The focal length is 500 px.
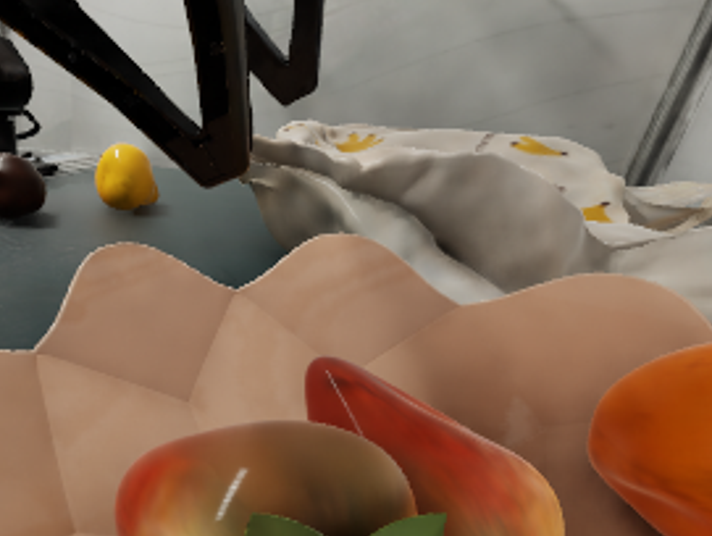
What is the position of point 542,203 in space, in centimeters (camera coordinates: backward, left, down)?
(-37.8, -9.2, -3.0)

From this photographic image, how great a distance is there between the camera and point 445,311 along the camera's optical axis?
0.220 meters

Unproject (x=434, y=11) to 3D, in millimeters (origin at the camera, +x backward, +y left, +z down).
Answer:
(-829, -60, -324)

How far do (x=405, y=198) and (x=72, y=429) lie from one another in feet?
0.955

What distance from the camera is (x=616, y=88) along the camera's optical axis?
833 millimetres

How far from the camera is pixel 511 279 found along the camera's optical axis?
0.390 metres

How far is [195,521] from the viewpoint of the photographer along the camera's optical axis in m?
0.064

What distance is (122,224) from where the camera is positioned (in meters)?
0.458

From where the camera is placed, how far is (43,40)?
11.2cm

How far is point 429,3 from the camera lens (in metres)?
0.827

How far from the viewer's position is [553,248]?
0.382 meters

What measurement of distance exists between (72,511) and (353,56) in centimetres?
83.1
